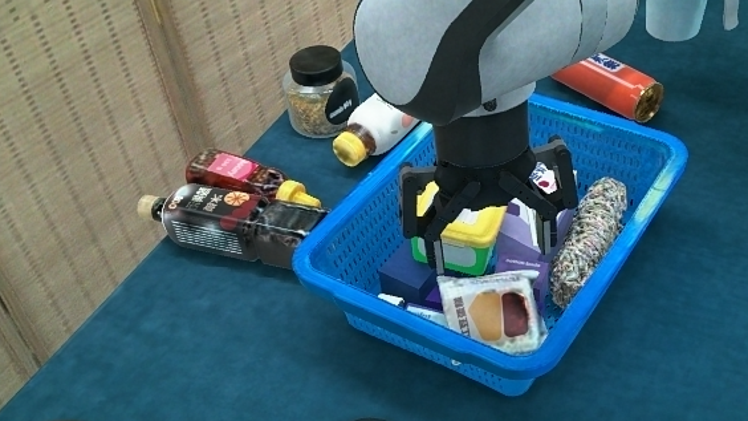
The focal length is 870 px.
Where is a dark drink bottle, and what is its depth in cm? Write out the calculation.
Pixel: (227, 219)
Edge pixels: (231, 257), (244, 192)
Size in the image = √((244 - 231)² + (257 - 192)²) = 66 px
Actual size ≈ 7.1 cm
Depth = focal length · actual size / size in the image = 870 · 7.1 / 66 = 93.6 cm
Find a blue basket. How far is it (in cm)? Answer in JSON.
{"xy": [653, 177], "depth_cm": 90.0}
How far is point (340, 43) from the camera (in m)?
1.879
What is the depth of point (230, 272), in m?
0.937
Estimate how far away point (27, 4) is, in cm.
132.2
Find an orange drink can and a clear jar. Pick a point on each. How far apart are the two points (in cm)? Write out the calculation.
Orange drink can: at (630, 83), depth ≈ 102.9 cm
Clear jar: at (317, 116), depth ≈ 106.8 cm
Gap across the image ≈ 37.5 cm
Depth gap = 106.8 - 102.9 = 3.9 cm
Straight-line distance = √(gap across the image² + depth gap²) = √(37.5² + 3.9²) = 37.7 cm
